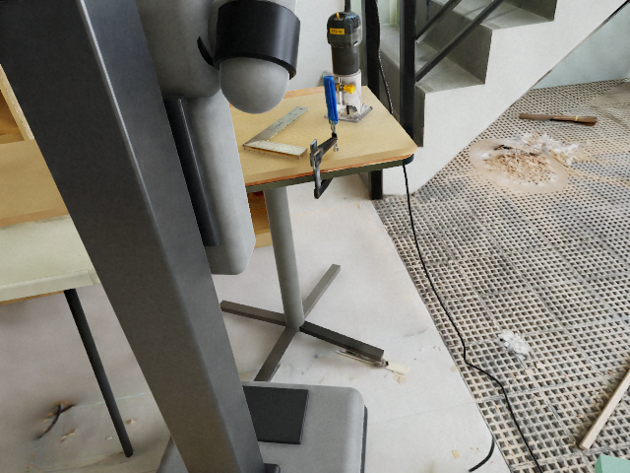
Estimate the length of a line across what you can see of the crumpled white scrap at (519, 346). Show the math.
True span ≈ 10.2 cm
Endpoints: (503, 333), (529, 355)
Span in the image = √((529 - 503)² + (355 - 333)²) = 34 px
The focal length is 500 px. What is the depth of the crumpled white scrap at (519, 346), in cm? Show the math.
Depth = focal length × true span / span in the image = 500 × 10.2 / 34 = 150.0 cm
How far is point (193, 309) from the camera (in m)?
0.653
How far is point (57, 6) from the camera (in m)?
0.417
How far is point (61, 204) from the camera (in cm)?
102.1
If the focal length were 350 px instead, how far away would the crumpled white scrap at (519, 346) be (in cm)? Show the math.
Depth = focal length × true span / span in the image = 350 × 10.2 / 34 = 105.0 cm
